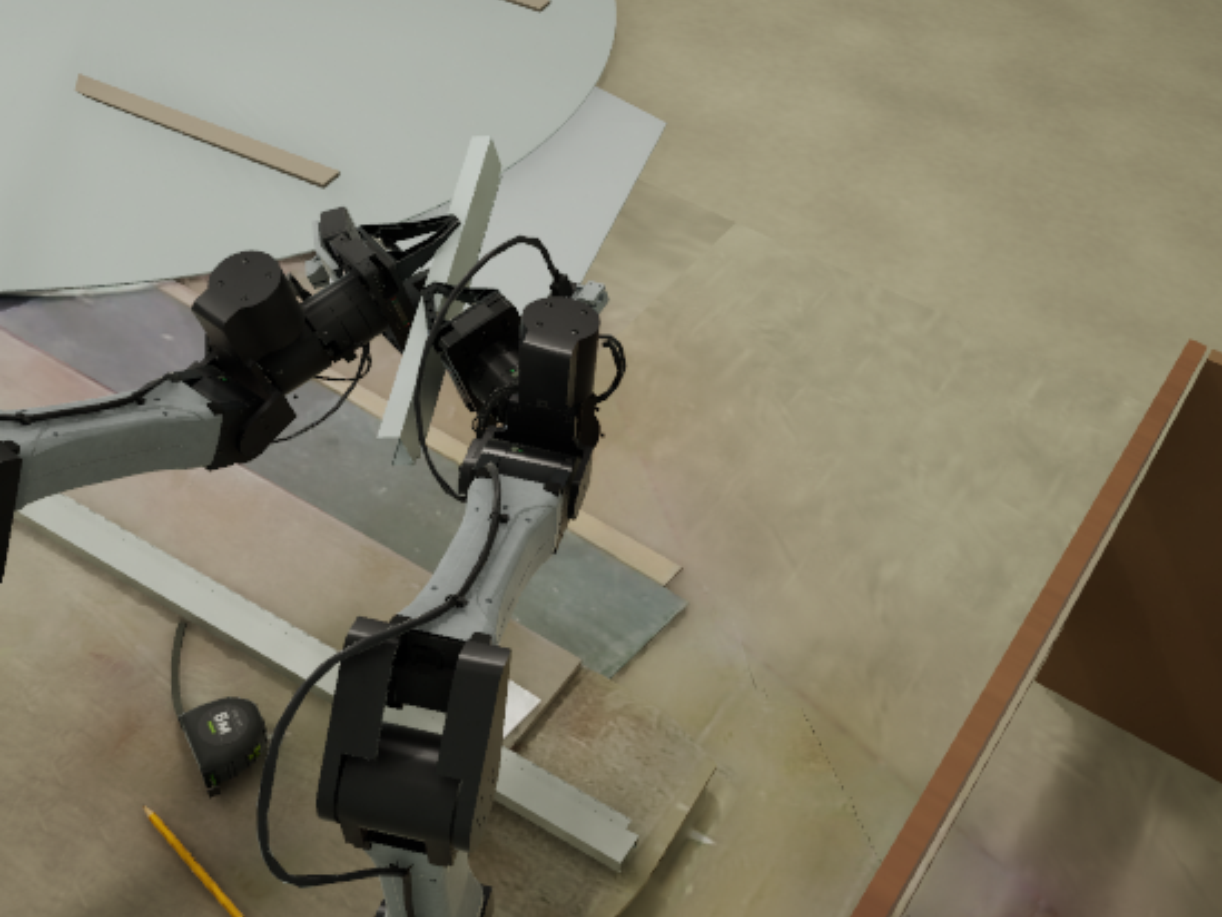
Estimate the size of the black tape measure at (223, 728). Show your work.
Real size ≈ 6.9 cm
Endpoints: (213, 701), (241, 771)
Apparent size = √((241 - 213)² + (771 - 701)²) = 75 px
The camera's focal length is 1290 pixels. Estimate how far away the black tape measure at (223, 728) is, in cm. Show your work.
Depth = focal length × real size / apparent size = 1290 × 6.9 / 75 = 118.7 cm
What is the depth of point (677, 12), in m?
2.315
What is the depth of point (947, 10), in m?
2.453
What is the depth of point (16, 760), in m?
1.139
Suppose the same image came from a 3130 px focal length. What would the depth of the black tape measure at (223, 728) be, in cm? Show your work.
Depth = focal length × real size / apparent size = 3130 × 6.9 / 75 = 288.0 cm
